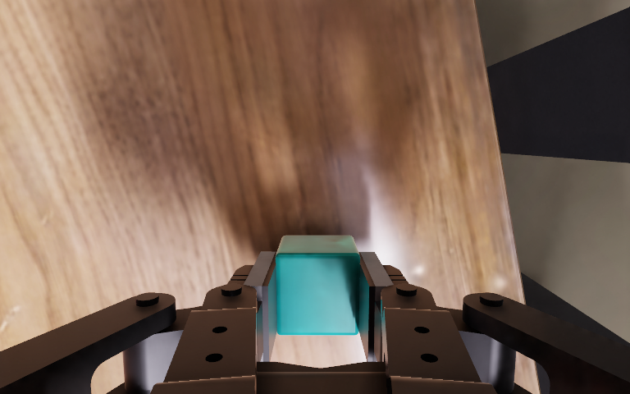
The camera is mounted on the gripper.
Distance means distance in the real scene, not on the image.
How far is the spot at (564, 71) away from the spot at (282, 176)?
44.3 centimeters.
Is it the spot at (208, 66) or the spot at (394, 329) that's farther from the camera?
The spot at (208, 66).
What's the depth of the spot at (274, 85) in this frame?
15.1 centimeters.
Which has the lower depth value, the spot at (564, 71) or the spot at (332, 51)?
The spot at (332, 51).
Find the distance between the spot at (282, 176) and the camera.
15.6 centimeters.
How far from the camera would you say the spot at (173, 40) is?
14.9 centimeters.
I'd like to know the distance between the spot at (208, 66) and the spot at (173, 40).
1.5 centimeters.
